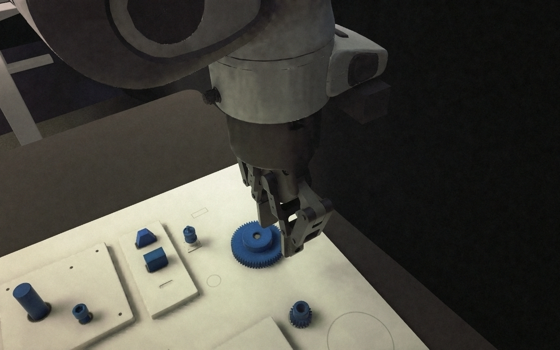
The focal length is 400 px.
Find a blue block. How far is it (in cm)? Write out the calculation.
Pixel: (158, 260)
Opposite edges: (146, 264), (165, 255)
Size in the image = sqrt((165 - 146)^2 + (264 - 255)^2) = 21 px
True size: about 2.1 cm
Distance from the camera = focal length * true size / size in the image = 400 * 2.1 / 21 = 40.0 cm
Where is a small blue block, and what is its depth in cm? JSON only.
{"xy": [143, 240], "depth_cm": 44.7}
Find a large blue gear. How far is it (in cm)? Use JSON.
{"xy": [267, 254], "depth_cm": 44.3}
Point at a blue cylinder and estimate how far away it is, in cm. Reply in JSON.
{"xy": [31, 297], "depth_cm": 36.8}
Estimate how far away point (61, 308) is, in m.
0.40
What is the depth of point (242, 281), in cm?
42.8
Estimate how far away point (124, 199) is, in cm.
52.8
